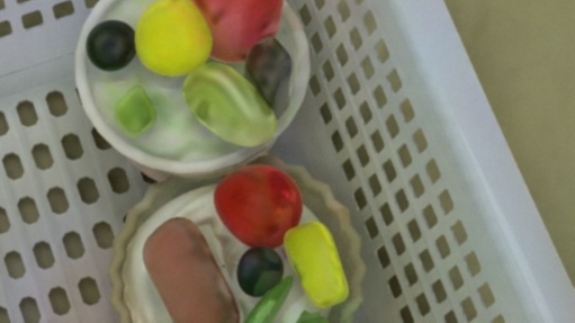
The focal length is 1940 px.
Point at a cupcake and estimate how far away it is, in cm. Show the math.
Pixel: (155, 41)
Opposite edges: (82, 105), (303, 32)
Size in the image = √((303 − 82)² + (105 − 32)²) = 233 px
Physical size ≈ 7.1 cm
Distance from the camera = focal length × physical size / size in the image = 1940 × 7.1 / 233 = 59.1 cm
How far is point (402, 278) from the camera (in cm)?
57.5
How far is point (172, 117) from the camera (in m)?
0.576
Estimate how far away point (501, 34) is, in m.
0.652
